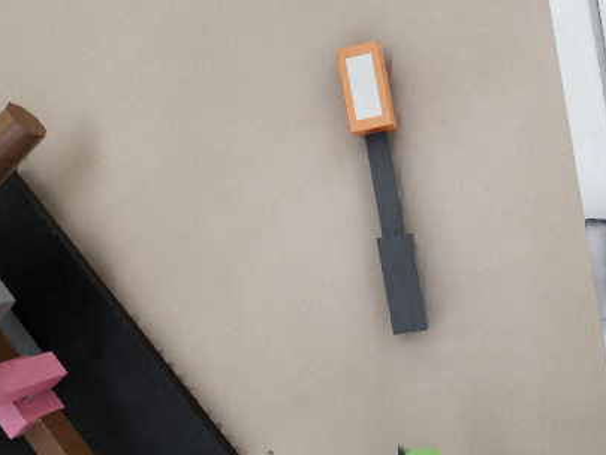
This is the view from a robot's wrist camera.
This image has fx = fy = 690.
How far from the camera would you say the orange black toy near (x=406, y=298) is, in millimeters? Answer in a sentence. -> From where the picture was taken, the orange black toy near (x=406, y=298) is about 238mm away.
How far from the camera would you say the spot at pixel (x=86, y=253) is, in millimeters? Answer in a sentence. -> From where the picture was taken, the spot at pixel (x=86, y=253) is about 285mm away.
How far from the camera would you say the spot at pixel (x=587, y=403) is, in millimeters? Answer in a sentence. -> From where the picture was taken, the spot at pixel (x=587, y=403) is about 234mm away.
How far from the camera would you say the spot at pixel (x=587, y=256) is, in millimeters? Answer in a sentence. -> From where the picture was taken, the spot at pixel (x=587, y=256) is about 234mm away.
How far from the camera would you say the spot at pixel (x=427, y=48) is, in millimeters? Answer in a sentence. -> From where the picture was taken, the spot at pixel (x=427, y=48) is about 249mm away.
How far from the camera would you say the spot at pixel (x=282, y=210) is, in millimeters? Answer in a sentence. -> From where the picture was taken, the spot at pixel (x=282, y=210) is about 263mm away.
